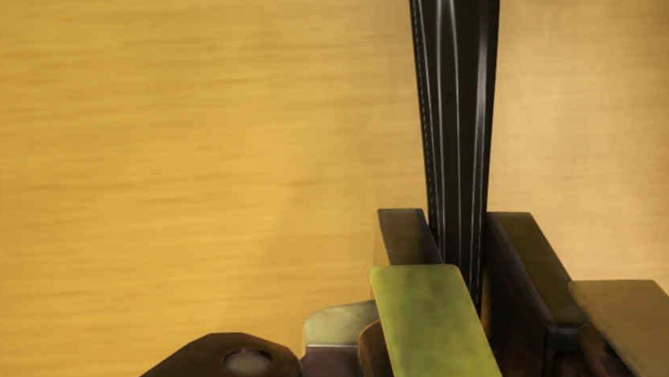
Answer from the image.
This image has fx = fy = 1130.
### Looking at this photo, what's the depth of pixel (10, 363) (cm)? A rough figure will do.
approximately 23cm

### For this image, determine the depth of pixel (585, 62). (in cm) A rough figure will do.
approximately 24cm

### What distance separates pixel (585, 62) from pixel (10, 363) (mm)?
approximately 134mm

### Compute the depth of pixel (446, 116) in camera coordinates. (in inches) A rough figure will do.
approximately 7in

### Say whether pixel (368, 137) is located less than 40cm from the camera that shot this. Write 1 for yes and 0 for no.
1

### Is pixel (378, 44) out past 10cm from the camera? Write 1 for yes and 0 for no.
1

